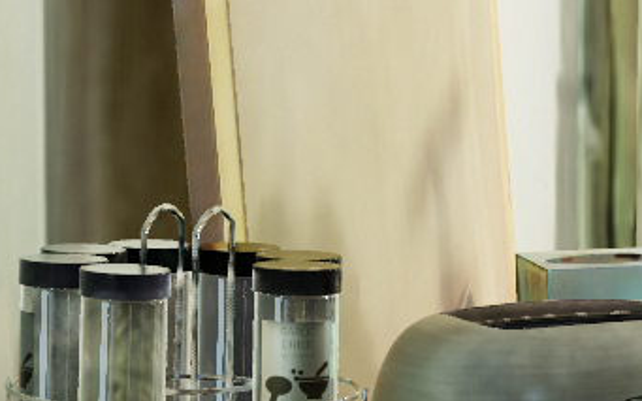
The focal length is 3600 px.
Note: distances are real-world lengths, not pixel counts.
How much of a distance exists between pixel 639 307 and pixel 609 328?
0.130 m

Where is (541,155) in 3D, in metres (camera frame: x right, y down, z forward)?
(0.232, -0.048, 3.796)

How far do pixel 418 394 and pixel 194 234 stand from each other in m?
0.206

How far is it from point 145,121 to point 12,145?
0.276 meters

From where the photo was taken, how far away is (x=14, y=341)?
2.019m

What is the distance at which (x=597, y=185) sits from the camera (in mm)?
4038

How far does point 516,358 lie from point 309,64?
0.435 m

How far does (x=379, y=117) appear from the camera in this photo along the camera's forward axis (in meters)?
2.491

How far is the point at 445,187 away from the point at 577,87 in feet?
4.414

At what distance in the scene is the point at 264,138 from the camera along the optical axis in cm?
217.6

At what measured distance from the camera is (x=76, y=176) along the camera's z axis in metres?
2.129

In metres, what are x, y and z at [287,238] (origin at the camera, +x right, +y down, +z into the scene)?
(-0.021, 0.023, 2.216)

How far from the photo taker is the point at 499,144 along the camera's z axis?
2.939m

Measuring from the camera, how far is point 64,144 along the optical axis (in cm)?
210.5

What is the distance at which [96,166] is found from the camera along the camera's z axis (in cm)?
217.1

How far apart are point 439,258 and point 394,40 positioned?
0.646ft

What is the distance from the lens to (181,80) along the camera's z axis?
6.804 feet

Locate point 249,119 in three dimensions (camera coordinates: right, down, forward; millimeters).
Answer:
(-43, -48, 2143)
